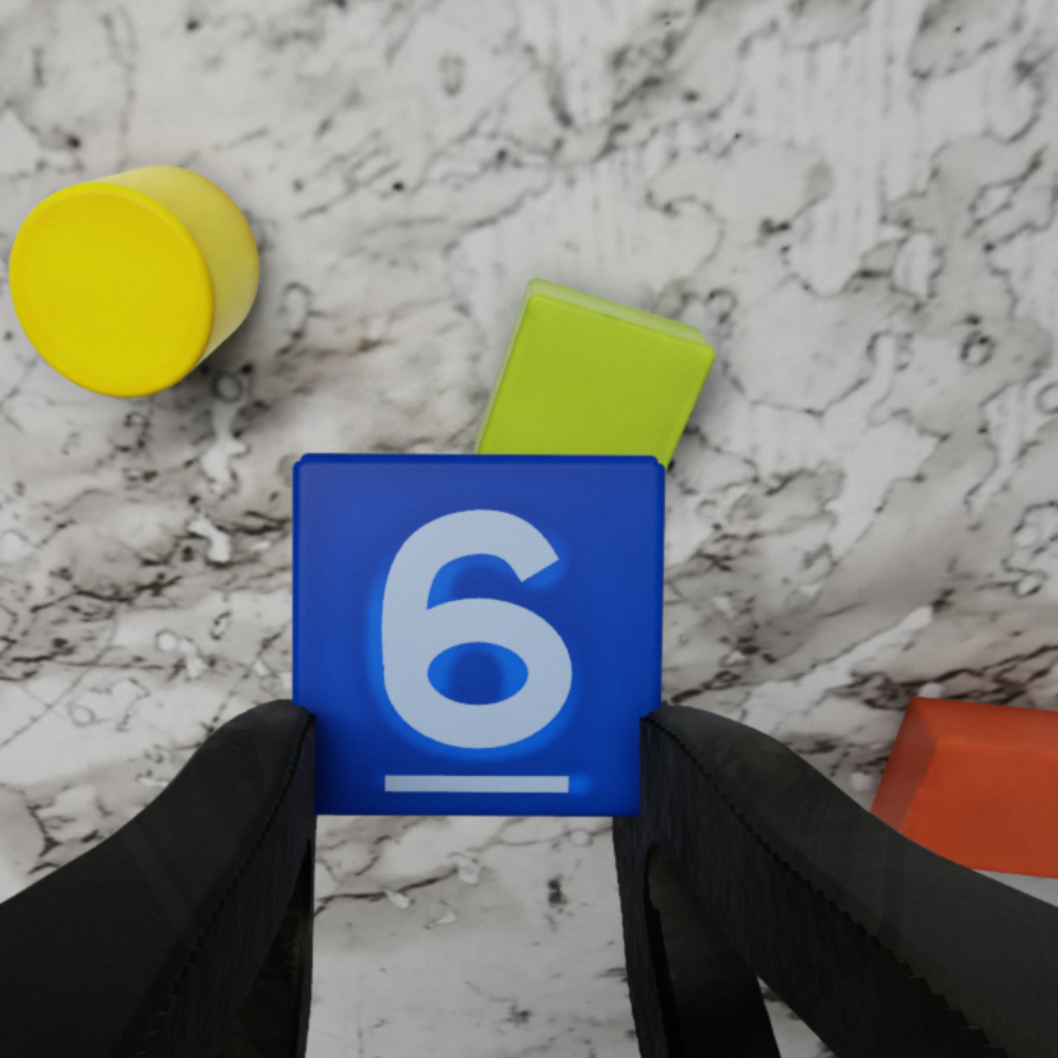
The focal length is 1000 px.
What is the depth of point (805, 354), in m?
0.167
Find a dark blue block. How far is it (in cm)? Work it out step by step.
Pixel: (412, 678)
Endpoints: (292, 633), (662, 636)
Apparent size = √((662 − 292)² + (636 − 633)²) = 370 px
Actual size ≈ 3.0 cm
Depth = focal length × actual size ÷ apparent size = 1000 × 3.0 ÷ 370 = 8.1 cm
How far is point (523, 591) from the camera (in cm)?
8.0
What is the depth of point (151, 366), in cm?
14.6
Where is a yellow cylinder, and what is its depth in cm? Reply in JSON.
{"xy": [110, 299], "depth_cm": 14.2}
